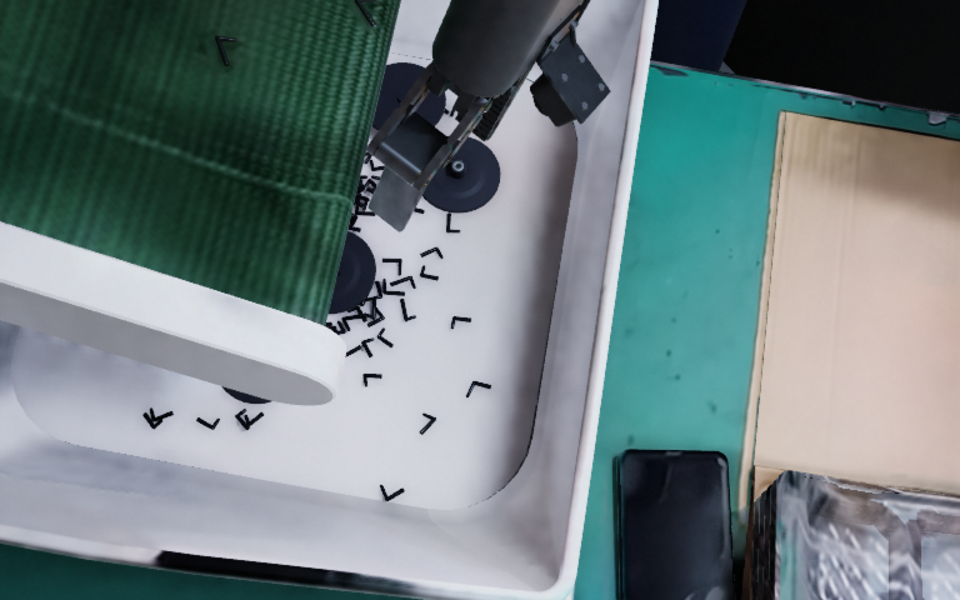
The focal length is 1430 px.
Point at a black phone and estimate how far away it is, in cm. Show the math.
Location: (688, 550)
Endpoints: (617, 525), (731, 523)
Apparent span = √((731 - 617)² + (525 - 523)²) = 114 px
Actual span ≈ 7.7 cm
Depth = focal length · actual span / apparent span = 1430 · 7.7 / 114 = 96.6 cm
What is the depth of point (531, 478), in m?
0.971
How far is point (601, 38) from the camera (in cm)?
105.0
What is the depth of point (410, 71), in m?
1.079
